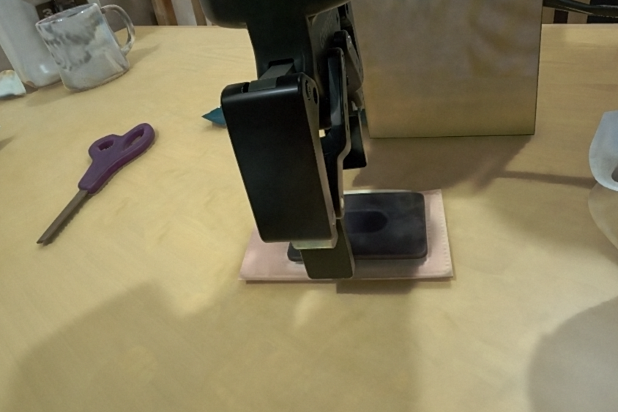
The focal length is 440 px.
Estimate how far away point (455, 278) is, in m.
0.218
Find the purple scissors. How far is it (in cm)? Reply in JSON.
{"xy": [96, 174], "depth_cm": 39.8}
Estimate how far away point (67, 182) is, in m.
0.423
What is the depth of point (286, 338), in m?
0.214
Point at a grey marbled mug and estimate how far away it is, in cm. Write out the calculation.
Position in the image: (83, 44)
Opposite edges: (54, 60), (132, 23)
Size in the image = √((132 - 54)² + (60 - 23)²) = 86 px
Physical size ≈ 13.8 cm
Depth = focal length × physical size / size in the image = 440 × 13.8 / 86 = 70.6 cm
